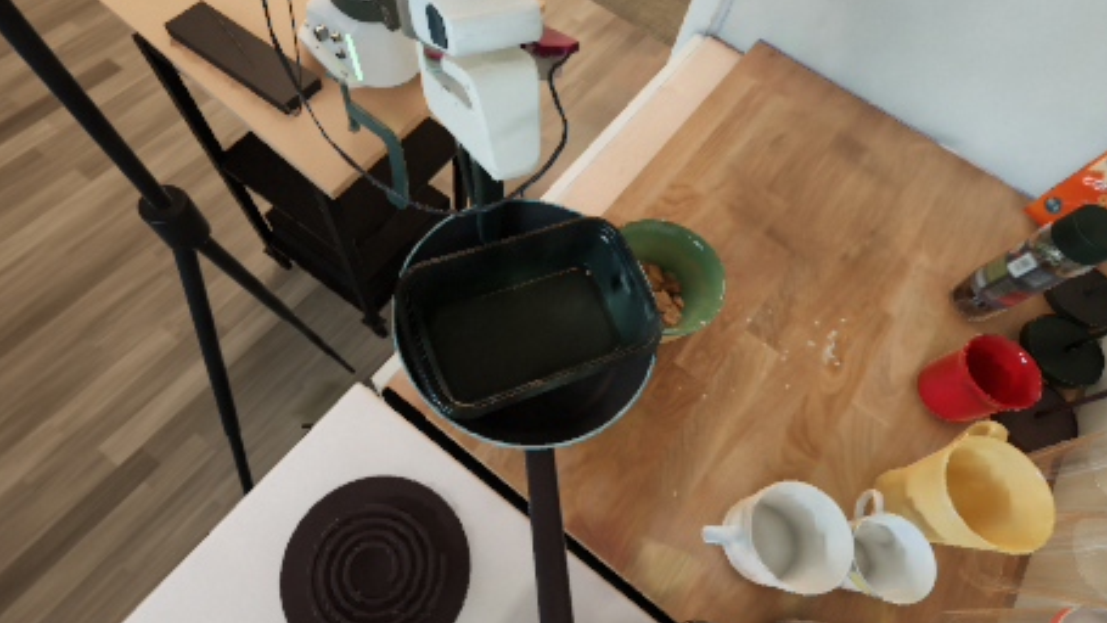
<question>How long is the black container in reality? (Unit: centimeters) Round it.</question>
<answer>22 cm.</answer>
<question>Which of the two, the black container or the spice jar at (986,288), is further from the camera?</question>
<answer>The spice jar.</answer>
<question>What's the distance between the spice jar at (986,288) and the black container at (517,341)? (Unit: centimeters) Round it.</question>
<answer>62 cm.</answer>
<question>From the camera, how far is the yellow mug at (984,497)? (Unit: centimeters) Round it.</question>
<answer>55 cm.</answer>
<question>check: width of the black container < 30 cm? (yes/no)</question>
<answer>Yes.</answer>
